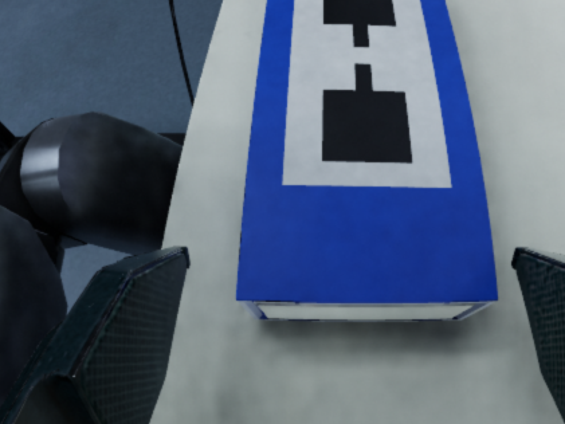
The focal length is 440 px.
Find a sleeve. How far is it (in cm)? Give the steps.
Pixel: (365, 153)
Edge pixels: (251, 126), (474, 126)
Size in the image = 474 - 251 = 223 px
True size ≈ 6.3 cm
Depth = focal length * true size / size in the image = 440 * 6.3 / 223 = 12.4 cm
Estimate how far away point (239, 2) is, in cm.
18.3
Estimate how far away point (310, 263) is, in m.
0.10
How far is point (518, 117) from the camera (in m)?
0.15
